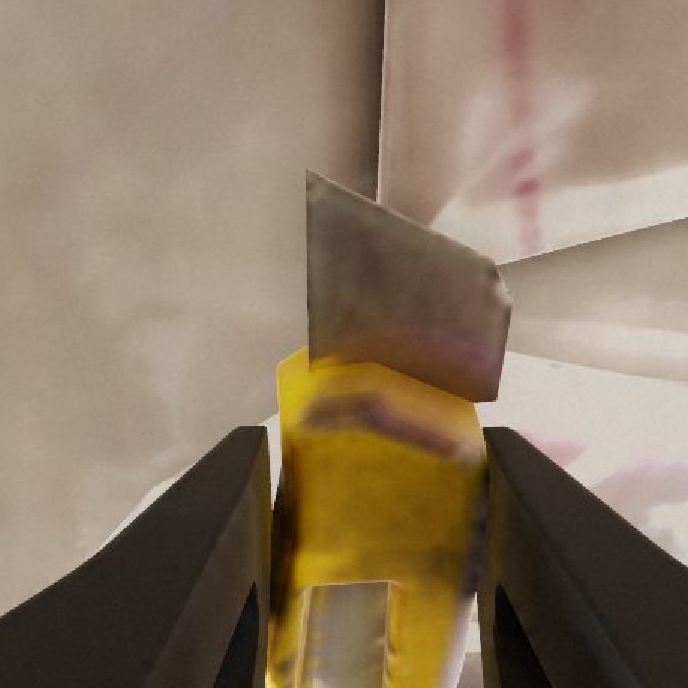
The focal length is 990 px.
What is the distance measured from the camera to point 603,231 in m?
0.12

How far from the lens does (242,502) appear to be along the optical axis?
0.07 m

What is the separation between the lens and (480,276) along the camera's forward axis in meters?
0.08

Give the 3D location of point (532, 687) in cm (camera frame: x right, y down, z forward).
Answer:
(1.5, 2.8, 8.1)

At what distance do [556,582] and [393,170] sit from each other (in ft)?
0.20

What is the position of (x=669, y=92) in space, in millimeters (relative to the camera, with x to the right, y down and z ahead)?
(35, -27, 107)

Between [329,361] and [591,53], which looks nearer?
[329,361]

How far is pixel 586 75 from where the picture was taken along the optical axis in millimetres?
104

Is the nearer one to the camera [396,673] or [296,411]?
[296,411]

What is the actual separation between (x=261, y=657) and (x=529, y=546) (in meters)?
0.03

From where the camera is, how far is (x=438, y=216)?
0.11m

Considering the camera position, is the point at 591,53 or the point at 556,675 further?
the point at 591,53

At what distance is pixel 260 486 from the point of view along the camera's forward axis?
8.5 cm

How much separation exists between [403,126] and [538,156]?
0.053ft

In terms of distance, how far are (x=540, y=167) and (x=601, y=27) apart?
0.02 meters

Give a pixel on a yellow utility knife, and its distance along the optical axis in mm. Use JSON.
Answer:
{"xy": [378, 339], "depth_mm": 81}

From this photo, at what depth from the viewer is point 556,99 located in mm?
106

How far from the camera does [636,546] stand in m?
0.06
